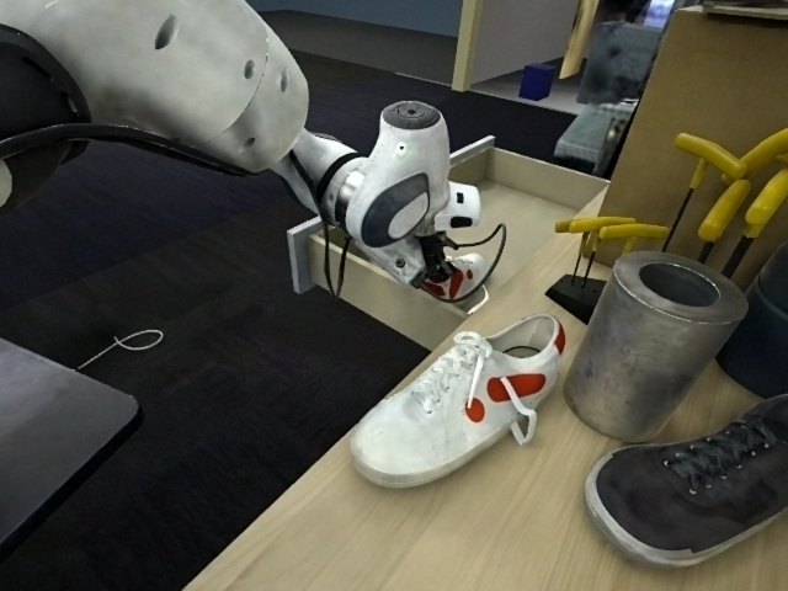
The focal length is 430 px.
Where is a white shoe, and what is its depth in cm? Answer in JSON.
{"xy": [450, 399], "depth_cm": 38.3}
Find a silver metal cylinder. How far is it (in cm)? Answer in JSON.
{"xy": [618, 377], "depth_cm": 37.9}
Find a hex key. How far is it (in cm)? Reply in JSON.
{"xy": [634, 233], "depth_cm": 49.8}
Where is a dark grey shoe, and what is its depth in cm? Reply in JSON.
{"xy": [648, 509], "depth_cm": 32.6}
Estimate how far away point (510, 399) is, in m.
0.404
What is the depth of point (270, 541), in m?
0.332
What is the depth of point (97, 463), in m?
0.406
